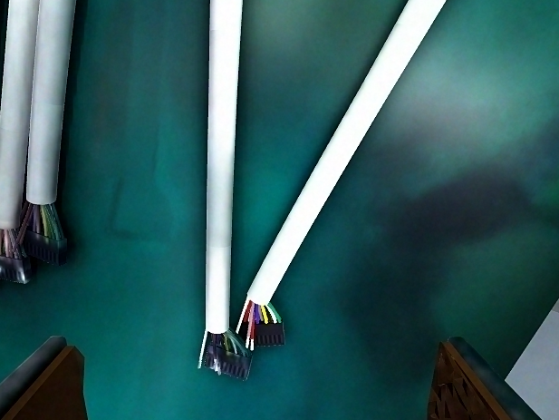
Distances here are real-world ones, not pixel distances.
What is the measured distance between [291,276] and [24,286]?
146mm

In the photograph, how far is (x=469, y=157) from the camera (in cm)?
16.7

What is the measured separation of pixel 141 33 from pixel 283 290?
0.142 metres

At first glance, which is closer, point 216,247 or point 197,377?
point 216,247

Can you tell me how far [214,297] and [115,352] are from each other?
78 mm

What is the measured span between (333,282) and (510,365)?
118 mm

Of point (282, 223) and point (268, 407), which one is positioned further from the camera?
point (268, 407)

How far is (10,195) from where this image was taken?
0.157 metres

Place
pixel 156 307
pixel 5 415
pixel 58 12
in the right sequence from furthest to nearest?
pixel 156 307, pixel 58 12, pixel 5 415

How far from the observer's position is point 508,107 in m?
0.161

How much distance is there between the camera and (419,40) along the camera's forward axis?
14.3 centimetres

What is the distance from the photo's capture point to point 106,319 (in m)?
0.190

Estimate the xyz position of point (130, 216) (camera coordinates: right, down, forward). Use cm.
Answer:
(-7.6, 0.3, 17.3)

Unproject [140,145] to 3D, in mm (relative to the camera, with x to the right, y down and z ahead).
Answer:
(-67, -31, 163)

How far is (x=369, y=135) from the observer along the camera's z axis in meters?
0.164

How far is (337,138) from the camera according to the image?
0.154 meters

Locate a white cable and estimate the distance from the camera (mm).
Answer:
[387,67], 145 mm

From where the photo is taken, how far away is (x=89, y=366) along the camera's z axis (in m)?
0.199
